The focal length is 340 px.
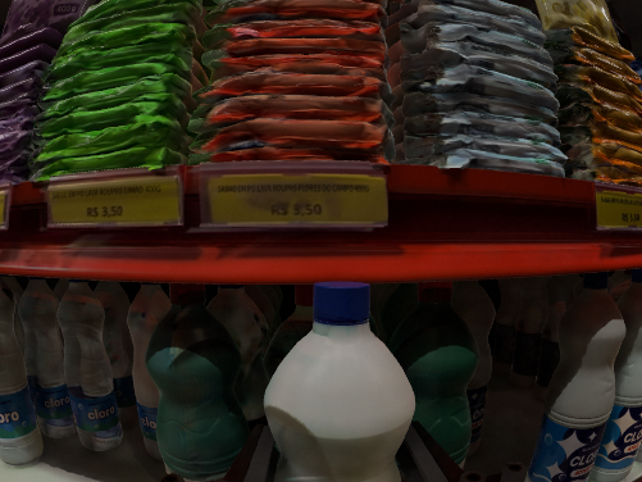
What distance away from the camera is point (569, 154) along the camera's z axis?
23.5 cm

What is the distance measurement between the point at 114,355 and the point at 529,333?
27.81 inches

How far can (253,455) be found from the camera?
12.9 centimetres

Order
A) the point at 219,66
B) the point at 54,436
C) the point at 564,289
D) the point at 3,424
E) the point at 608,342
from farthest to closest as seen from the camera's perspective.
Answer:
the point at 564,289 → the point at 54,436 → the point at 3,424 → the point at 608,342 → the point at 219,66

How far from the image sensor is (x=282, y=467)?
0.479 feet

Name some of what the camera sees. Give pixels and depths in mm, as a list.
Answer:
- reddish-brown bag (224, 48): 196 mm
- silvery-grey bag (496, 55): 197 mm
- bleach bottle (599, 317): 230 mm

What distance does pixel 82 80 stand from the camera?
0.19m

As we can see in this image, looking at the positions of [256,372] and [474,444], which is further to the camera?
[474,444]

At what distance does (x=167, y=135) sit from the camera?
0.19m

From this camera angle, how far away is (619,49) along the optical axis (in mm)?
213

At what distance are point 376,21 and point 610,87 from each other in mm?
229

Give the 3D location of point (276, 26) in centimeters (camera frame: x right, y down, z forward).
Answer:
(-3.0, -14.4, 19.6)

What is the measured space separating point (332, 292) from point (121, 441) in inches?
17.70

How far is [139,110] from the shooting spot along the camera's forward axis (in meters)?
0.19

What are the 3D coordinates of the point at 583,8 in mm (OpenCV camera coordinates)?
(264, -233, 213)

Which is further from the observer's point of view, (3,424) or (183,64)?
(3,424)

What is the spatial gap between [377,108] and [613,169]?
216 millimetres

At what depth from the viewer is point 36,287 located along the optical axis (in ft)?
1.14
